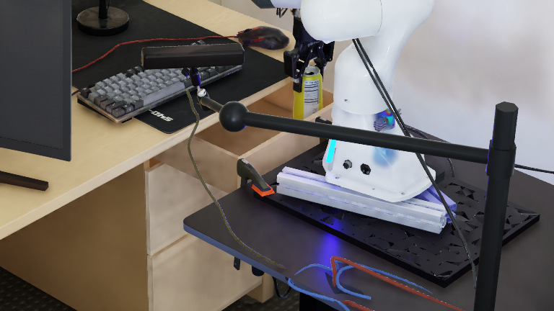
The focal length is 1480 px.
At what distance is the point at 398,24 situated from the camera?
2663mm

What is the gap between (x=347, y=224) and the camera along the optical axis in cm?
275.7

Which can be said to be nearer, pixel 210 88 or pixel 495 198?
pixel 495 198

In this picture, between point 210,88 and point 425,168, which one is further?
point 210,88

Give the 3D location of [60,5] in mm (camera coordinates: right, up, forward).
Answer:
(-376, 261, 2565)

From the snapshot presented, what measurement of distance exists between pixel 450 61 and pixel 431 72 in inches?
2.82

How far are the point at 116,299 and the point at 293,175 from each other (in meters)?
0.86

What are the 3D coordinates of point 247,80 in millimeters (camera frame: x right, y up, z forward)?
(-65, 164, 3221)

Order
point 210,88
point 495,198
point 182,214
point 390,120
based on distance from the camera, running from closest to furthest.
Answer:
point 495,198, point 390,120, point 210,88, point 182,214

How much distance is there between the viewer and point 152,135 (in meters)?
3.01

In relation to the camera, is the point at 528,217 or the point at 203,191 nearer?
the point at 528,217

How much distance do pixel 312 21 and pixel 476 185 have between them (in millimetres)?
538

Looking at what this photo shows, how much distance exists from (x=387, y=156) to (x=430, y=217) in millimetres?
138

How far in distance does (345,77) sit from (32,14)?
0.57 metres

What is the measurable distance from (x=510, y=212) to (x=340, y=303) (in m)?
0.44

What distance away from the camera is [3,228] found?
8.899ft

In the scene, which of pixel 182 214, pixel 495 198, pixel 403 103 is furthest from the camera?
pixel 403 103

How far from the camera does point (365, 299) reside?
101.27 inches

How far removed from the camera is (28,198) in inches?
110.01

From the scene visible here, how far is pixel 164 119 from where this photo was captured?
3.06m

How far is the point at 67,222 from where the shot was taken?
3526 millimetres

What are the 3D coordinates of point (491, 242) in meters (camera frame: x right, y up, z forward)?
(0.335, -0.137, 2.305)

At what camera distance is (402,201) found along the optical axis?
2763 millimetres
